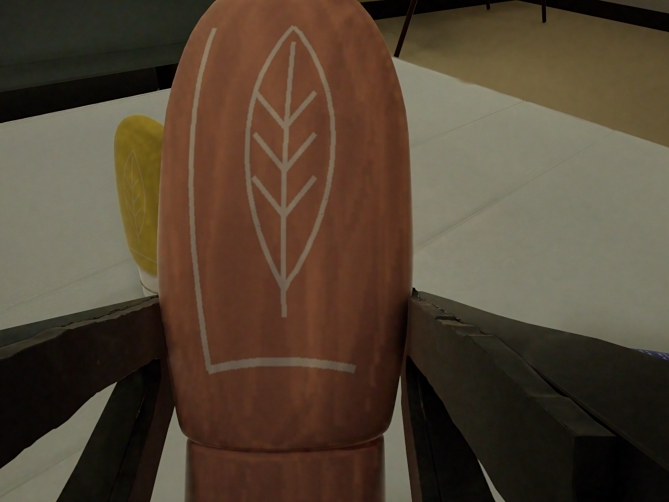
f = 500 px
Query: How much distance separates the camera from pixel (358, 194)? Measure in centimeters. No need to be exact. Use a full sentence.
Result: The camera is separated from pixel (358, 194) by 8 cm.
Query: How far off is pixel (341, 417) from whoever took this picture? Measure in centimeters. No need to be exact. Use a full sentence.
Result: From the lens, pixel (341, 417) is about 8 cm away.
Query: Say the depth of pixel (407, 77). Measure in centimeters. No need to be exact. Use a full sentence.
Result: In camera coordinates, pixel (407, 77) has a depth of 60 cm.
